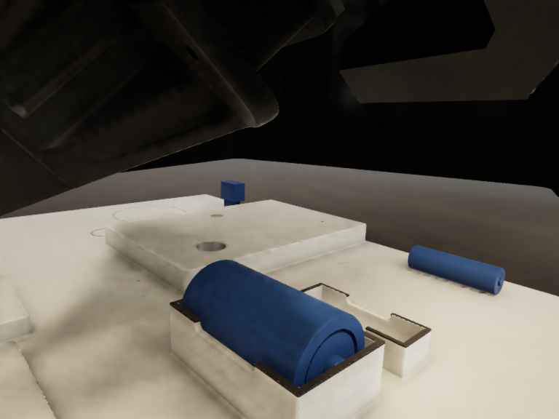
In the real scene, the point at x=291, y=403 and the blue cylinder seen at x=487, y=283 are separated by 15.0 centimetres, point to point.
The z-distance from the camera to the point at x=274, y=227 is 27.7 centimetres.
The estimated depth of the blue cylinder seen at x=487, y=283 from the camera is 21.0 centimetres.
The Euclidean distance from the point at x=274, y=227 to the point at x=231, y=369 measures 16.0 centimetres.
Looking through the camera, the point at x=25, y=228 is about 30.2 centimetres away.
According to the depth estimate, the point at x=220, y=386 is 12.8 centimetres from the camera.
